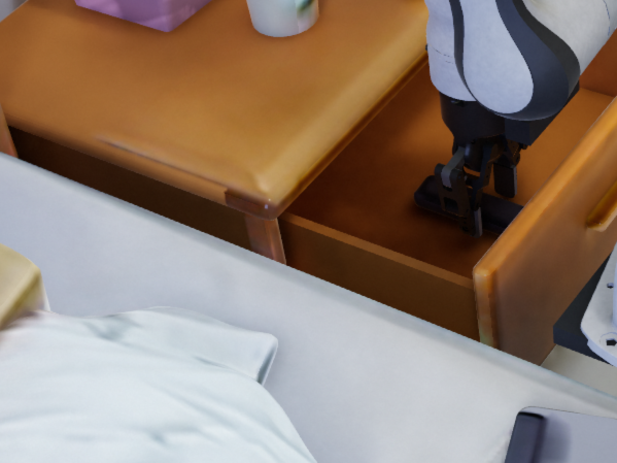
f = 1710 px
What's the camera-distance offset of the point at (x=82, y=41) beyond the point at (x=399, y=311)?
That's about 1.1 ft.
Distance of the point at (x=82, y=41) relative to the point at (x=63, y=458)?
My estimate is 2.1 ft.
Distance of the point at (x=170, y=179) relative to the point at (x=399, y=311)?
They're about 0.9 ft apart.
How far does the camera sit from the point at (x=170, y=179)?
Close to 4.9 ft.
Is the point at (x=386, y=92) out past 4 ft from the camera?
yes
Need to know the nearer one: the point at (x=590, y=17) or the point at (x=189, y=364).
I'd say the point at (x=189, y=364).
